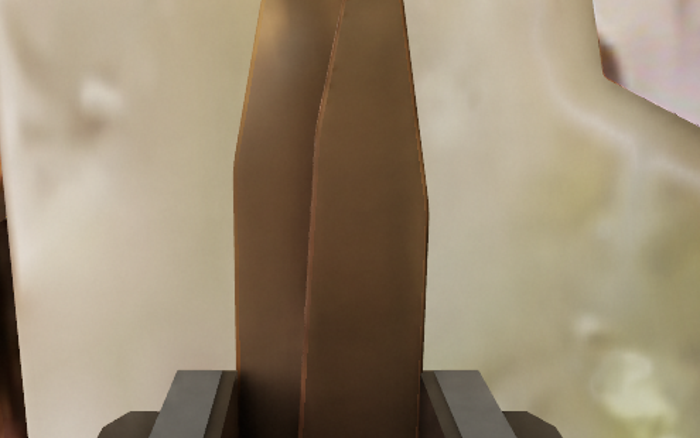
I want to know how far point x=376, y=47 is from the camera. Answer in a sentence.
That's 11.7 cm.
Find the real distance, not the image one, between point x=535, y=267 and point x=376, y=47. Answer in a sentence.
They're about 19.3 cm apart.
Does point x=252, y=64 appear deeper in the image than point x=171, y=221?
no
